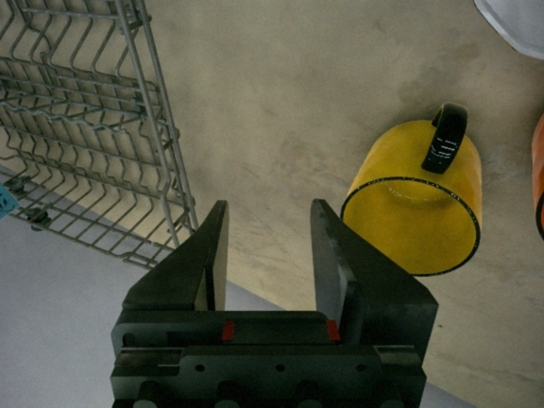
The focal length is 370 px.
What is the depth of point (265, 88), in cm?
32.9
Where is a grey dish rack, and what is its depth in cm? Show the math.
Position in the image: (36, 223)
Edges: (47, 6), (47, 231)
Span in the image = 231 - 6 = 225 px
True span ≈ 28.1 cm
Distance = focal length × true span / span in the image = 370 × 28.1 / 225 = 46.2 cm
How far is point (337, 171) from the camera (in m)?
0.351
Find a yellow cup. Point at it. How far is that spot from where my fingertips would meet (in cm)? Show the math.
Where the fingertips would meet: at (270, 225), depth ≈ 18.3 cm
Yellow cup: at (433, 175), depth ≈ 22.4 cm
Forward = object depth - fingertip depth = 22.4 - 18.3 = 4.1 cm
Right of the fingertips ≈ 9.9 cm
Down from the fingertips ≈ -2.8 cm
Total distance = √(forward² + right² + down²) = √(4.1² + 9.9² + (-2.8)²) = 11.1 cm
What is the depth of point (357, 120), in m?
0.310
